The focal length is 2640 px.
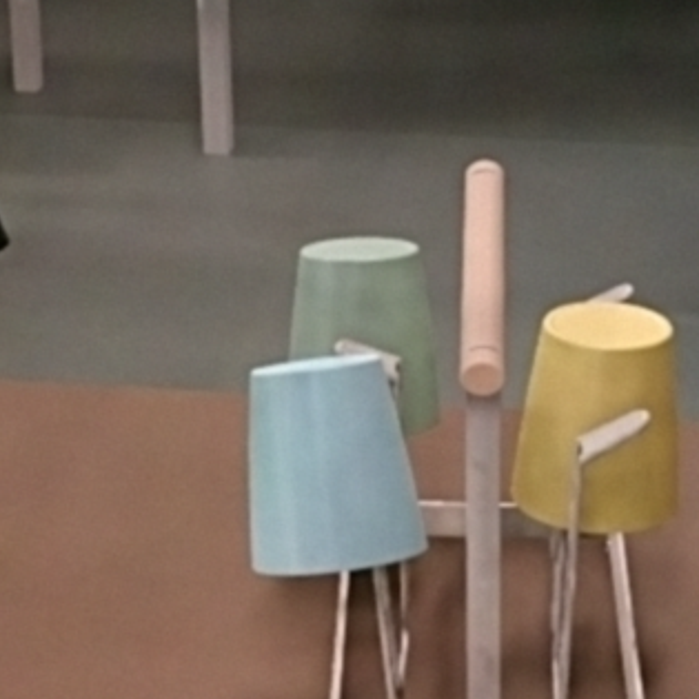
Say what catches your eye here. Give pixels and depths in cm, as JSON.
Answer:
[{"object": "cup rack", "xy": [484, 254], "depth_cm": 114.5}]

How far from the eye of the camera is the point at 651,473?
3.783ft

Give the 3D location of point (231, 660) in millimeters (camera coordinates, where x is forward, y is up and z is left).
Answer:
(1208, -143, 54)

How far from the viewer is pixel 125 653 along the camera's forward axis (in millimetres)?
1214

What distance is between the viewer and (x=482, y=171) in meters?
1.24

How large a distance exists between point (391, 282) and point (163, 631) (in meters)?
0.20

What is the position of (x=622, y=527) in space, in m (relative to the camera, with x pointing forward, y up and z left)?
(1.154, -0.077, -0.118)

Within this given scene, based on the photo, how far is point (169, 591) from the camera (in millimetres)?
1271

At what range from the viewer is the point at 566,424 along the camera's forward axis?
1145 millimetres

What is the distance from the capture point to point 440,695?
1.18m

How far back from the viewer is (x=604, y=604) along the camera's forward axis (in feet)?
4.12

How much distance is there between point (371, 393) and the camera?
1.09 m
